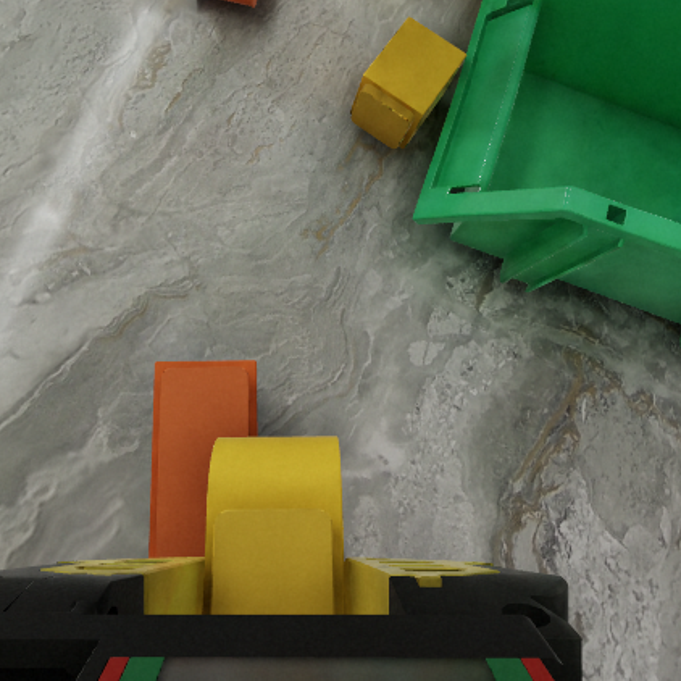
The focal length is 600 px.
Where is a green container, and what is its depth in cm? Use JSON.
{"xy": [646, 78], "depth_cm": 28.0}
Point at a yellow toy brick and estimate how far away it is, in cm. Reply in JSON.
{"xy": [378, 100], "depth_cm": 26.0}
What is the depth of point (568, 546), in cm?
25.1
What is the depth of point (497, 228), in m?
0.25
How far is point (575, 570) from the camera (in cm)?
24.9
